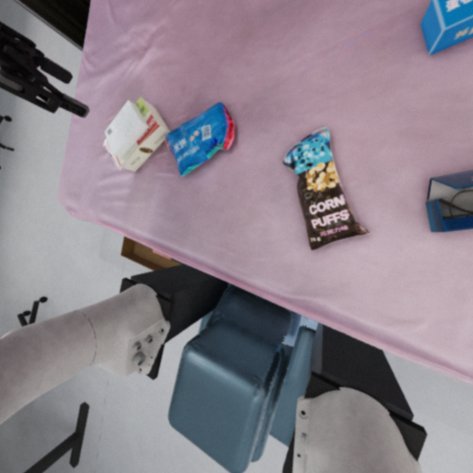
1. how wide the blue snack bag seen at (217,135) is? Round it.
9 cm
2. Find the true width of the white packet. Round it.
8 cm
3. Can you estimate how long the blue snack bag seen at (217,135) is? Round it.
16 cm
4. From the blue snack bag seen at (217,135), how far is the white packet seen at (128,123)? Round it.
22 cm
